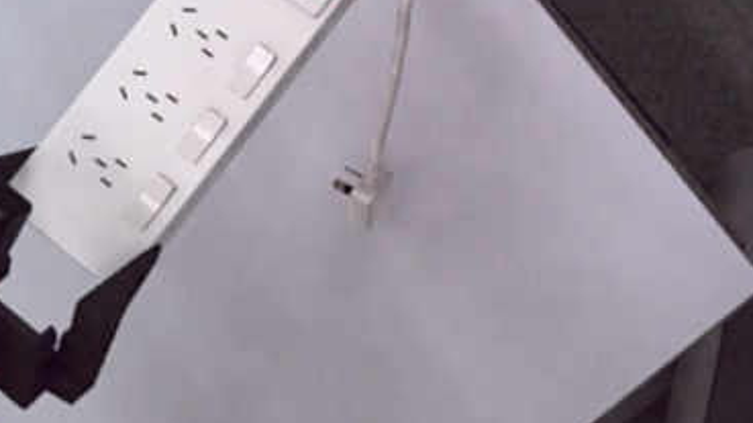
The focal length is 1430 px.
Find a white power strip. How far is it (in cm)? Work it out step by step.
Position in the image: (209, 27)
Edges: (129, 32), (254, 132)
Size in pixels = sqrt((254 - 129)^2 + (132 - 32)^2) = 160 px
Actual size: about 8.9 cm
Depth = focal length * actual size / size in pixels = 1430 * 8.9 / 160 = 79.5 cm
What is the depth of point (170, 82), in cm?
78.6
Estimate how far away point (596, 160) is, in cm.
97.0
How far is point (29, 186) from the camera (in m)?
0.776
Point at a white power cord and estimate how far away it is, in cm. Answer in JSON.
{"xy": [374, 203], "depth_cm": 92.9}
